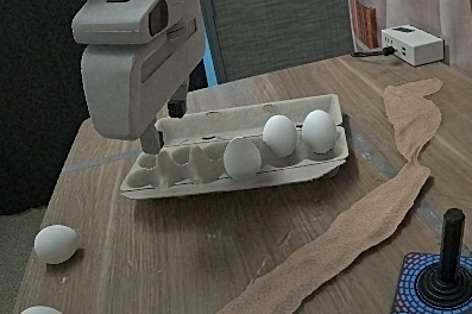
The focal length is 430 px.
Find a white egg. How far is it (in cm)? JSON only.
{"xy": [237, 154], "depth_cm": 48.1}
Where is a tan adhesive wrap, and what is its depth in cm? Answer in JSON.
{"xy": [255, 303], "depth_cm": 35.3}
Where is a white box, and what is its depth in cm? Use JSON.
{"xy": [420, 54], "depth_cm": 79.2}
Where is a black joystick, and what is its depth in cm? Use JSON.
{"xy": [434, 307], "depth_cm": 28.5}
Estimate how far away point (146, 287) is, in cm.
38.8
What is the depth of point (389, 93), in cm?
69.8
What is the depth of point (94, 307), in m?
0.365
